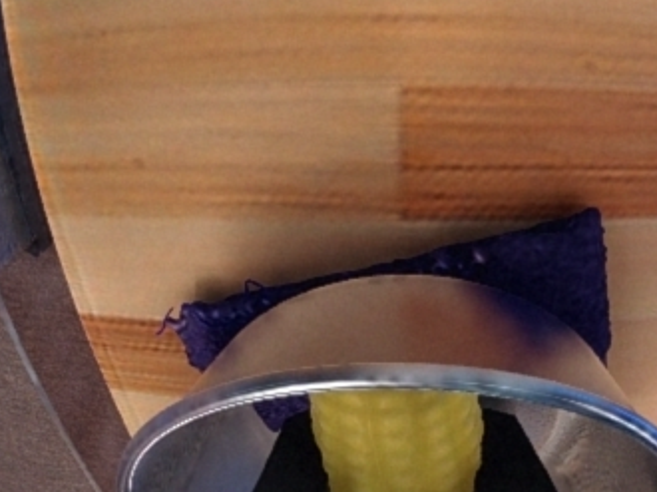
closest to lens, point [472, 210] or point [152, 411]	point [472, 210]
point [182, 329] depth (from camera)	129 mm
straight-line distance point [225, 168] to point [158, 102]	20 mm
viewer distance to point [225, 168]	115 mm
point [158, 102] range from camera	109 mm
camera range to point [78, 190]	123 mm
